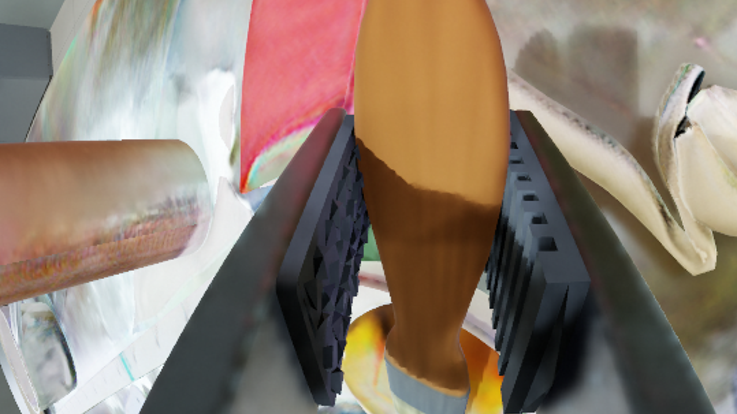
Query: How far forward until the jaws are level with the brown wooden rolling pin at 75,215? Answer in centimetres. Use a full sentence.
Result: The gripper's remaining advance to be level with the brown wooden rolling pin at 75,215 is 5.3 cm.
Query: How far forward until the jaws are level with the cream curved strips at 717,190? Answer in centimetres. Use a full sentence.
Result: The gripper's remaining advance to be level with the cream curved strips at 717,190 is 4.4 cm.
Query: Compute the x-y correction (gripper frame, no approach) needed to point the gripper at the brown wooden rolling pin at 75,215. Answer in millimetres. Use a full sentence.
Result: In the tool frame, pointing the fingers straight at the brown wooden rolling pin at 75,215 calls for a shift of 166 mm to the left and 55 mm down.
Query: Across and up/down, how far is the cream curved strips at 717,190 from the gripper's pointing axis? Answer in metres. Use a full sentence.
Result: Aligning the claw with the cream curved strips at 717,190 in the gripper's frame takes 0.106 m to the right and 0.031 m down.
